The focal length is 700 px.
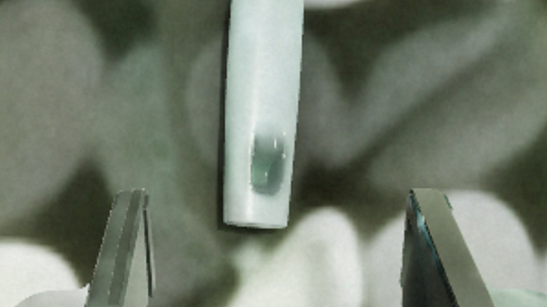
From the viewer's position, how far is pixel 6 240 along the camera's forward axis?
22.1 cm

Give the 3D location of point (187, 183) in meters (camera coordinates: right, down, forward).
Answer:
(-0.030, 0.010, 0.242)

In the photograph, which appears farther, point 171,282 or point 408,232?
point 171,282

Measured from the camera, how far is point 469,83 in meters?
0.224

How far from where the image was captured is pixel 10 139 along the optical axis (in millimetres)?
234

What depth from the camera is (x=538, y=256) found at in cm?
22.0

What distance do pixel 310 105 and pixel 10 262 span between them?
4.34 inches

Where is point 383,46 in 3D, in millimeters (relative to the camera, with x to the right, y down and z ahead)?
(37, -36, 239)

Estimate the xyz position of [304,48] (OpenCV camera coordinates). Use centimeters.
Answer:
(1.1, -3.7, 24.4)

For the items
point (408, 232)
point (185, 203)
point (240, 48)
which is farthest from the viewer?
point (185, 203)

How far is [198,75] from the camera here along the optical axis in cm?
24.8

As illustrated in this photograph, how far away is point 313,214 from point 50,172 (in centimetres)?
8.8

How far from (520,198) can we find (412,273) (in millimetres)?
102

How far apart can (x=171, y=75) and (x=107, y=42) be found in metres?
0.025

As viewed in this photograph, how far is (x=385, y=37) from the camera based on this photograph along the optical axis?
0.240 meters

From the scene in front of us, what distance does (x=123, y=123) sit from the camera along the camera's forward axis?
0.236 meters

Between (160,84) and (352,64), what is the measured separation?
67mm

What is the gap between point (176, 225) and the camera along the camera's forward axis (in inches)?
9.31

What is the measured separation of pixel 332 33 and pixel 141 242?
0.137 metres

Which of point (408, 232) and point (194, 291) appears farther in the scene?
point (194, 291)

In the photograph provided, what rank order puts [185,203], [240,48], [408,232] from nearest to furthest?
1. [408,232]
2. [240,48]
3. [185,203]

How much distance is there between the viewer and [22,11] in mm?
237
